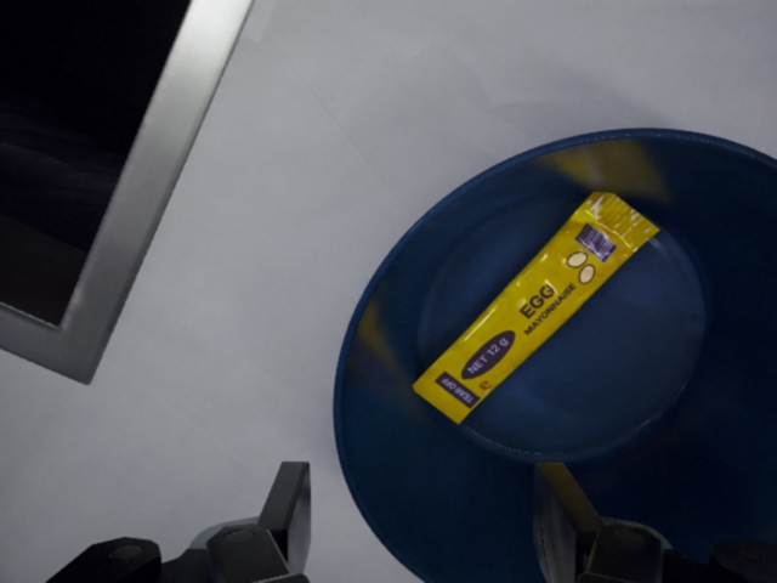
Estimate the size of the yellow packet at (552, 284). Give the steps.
Physical span ≈ 10.7 cm
Edge pixels: (433, 404), (631, 206)
Apparent span = √((631 - 433)² + (404 - 206)²) = 280 px
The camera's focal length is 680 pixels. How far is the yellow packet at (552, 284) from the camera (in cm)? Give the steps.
Depth = focal length × physical span / apparent span = 680 × 10.7 / 280 = 26.0 cm
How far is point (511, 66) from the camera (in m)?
0.246
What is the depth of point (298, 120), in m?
0.251
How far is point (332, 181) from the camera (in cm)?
25.8
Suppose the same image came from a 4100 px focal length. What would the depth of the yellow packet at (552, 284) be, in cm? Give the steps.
Depth = focal length × physical span / apparent span = 4100 × 10.7 / 280 = 156.7 cm
